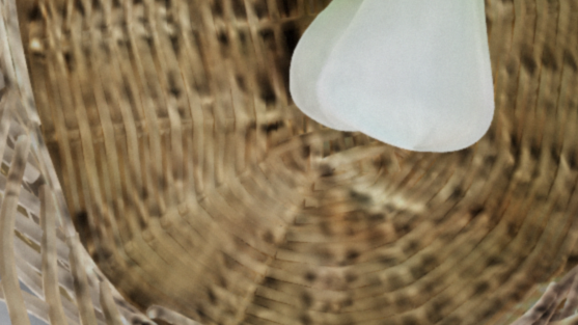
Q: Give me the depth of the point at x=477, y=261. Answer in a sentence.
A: Measured from the camera, the point at x=477, y=261 is 26.3 centimetres away.
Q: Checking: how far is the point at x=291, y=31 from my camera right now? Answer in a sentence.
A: The point at x=291, y=31 lies at roughly 27.0 centimetres from the camera.
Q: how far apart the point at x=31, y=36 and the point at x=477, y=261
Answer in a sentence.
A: Going straight from the point at x=31, y=36 to the point at x=477, y=261 covers 13.2 centimetres.
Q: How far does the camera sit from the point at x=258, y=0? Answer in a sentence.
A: Measured from the camera, the point at x=258, y=0 is 27.0 centimetres away.
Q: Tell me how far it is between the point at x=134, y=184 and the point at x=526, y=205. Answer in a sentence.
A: The straight-line distance between the point at x=134, y=184 and the point at x=526, y=205 is 10.3 centimetres.
